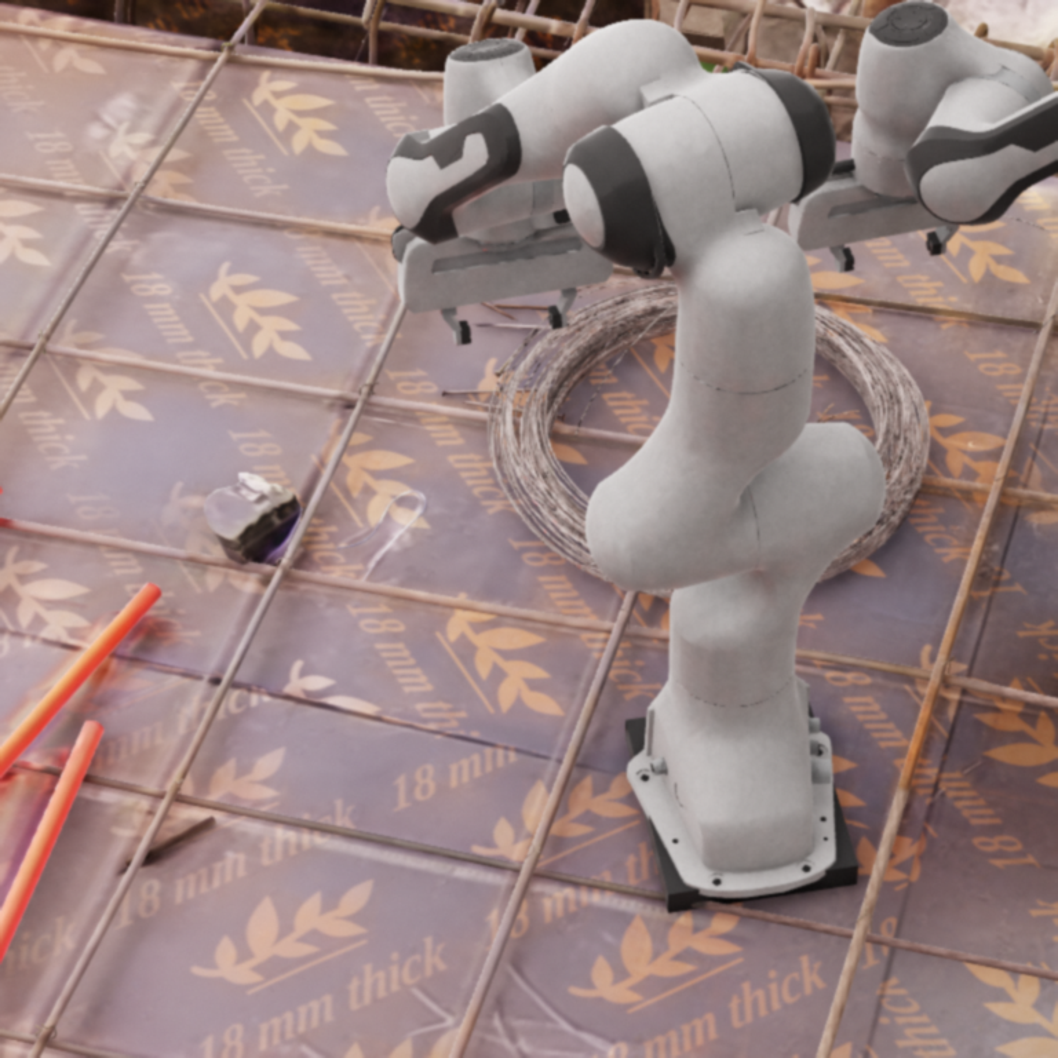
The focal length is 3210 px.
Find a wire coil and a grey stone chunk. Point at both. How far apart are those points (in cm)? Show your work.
Wire coil: at (540, 458), depth ≈ 316.2 cm
Grey stone chunk: at (251, 518), depth ≈ 310.5 cm
Difference in the image plane ≈ 28.7 cm
Depth difference = 316.2 - 310.5 = 5.7 cm
Total distance = √(difference in the image plane² + depth difference²) = √(28.7² + 5.7²) = 29.3 cm
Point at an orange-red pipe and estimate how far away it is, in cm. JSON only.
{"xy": [68, 783], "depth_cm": 290.4}
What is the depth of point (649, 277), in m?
2.465
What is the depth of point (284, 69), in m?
3.672
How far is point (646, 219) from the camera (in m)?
2.421
